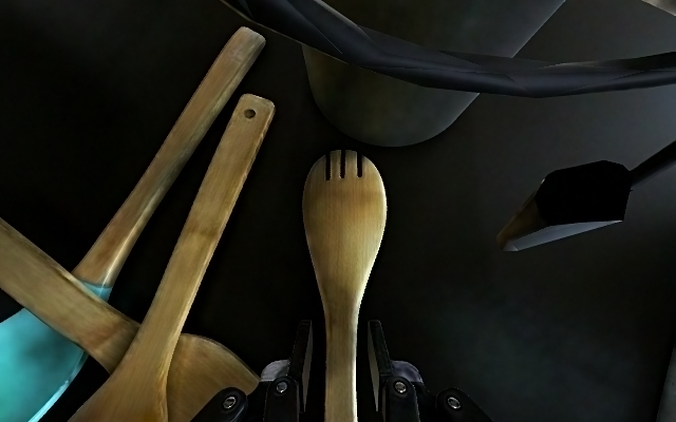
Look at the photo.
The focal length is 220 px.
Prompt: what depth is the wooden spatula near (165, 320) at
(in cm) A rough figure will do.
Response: 13cm, roughly.

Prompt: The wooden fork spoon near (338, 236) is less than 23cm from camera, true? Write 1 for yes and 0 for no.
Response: 1

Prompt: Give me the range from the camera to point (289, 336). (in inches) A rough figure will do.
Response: 6in.

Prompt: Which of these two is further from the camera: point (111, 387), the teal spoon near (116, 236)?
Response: Farther: the teal spoon near (116, 236)

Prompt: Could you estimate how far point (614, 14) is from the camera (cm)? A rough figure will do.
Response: It's 19cm away.

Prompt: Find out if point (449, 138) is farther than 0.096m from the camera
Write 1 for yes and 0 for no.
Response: 1

